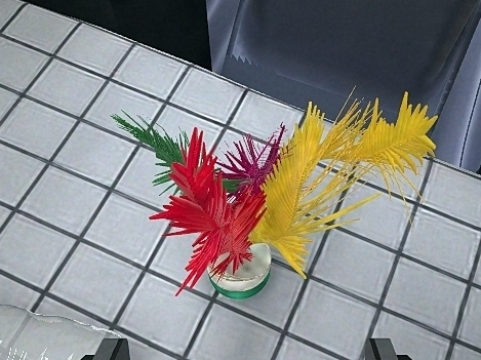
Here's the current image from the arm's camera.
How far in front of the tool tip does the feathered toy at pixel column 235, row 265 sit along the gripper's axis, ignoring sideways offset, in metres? about 0.100 m
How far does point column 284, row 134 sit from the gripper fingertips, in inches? about 8.5 in
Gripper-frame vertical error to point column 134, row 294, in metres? down by 0.055 m
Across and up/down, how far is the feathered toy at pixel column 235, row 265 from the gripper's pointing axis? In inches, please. left by 0.4 in, then down by 0.7 in
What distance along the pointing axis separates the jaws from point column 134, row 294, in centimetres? about 13.1 cm
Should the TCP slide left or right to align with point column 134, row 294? left
